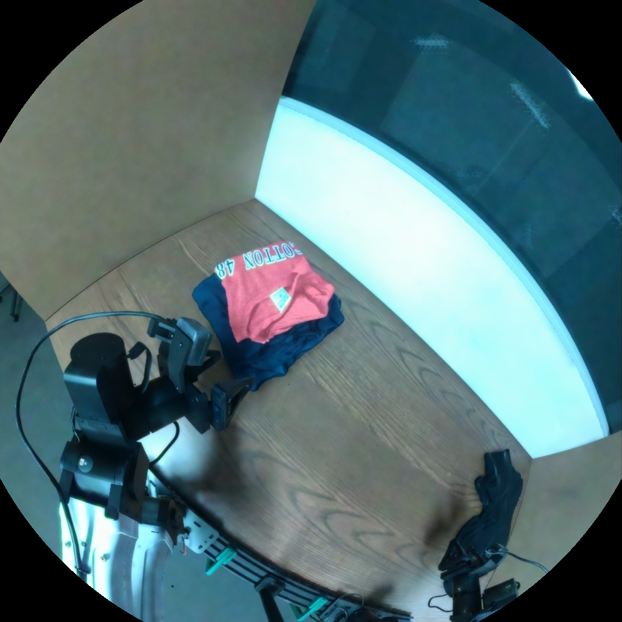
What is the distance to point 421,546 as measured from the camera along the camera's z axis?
0.372 metres

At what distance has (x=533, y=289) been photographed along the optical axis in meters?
0.405

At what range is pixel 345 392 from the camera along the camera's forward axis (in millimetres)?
553

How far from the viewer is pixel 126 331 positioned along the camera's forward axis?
44.8cm

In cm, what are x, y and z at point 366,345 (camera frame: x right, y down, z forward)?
(15.0, 9.4, 64.0)

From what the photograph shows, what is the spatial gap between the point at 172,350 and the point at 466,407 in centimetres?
82.0

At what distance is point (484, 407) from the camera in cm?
66.5

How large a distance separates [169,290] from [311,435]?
48.1 centimetres

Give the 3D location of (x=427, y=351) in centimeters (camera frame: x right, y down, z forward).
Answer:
(36.8, 12.8, 70.2)

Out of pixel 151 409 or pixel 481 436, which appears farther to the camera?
pixel 481 436

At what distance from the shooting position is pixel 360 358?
0.614m

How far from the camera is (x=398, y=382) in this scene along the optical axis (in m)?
0.611

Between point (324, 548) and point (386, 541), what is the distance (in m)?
0.157

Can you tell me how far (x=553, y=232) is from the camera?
1.150ft

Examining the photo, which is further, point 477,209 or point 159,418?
point 477,209

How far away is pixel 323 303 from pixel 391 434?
37.0cm

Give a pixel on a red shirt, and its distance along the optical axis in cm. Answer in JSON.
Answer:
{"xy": [252, 286], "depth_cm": 47.1}
